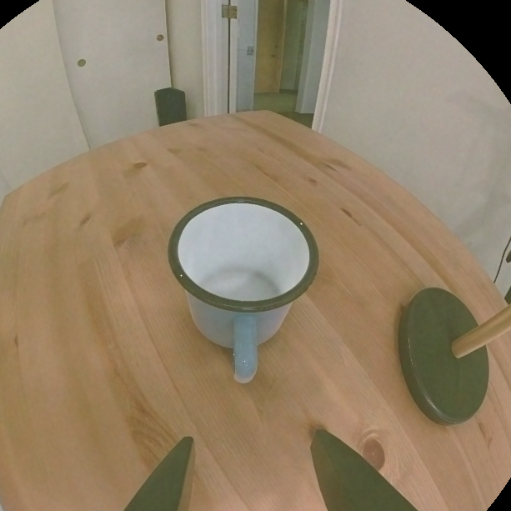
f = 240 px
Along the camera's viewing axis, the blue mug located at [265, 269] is 210mm out.
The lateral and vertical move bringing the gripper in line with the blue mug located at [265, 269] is 27mm right and 51mm up.
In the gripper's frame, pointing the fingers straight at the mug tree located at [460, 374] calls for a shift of 226mm right and 33mm down.
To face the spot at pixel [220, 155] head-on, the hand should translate 15mm left and 224mm up.
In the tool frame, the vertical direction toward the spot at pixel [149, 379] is down.
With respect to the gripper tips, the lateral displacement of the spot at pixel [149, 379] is 68mm left.
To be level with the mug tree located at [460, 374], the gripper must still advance 57mm.
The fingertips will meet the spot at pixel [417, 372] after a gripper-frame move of 157mm right, 22mm down and 68mm forward.
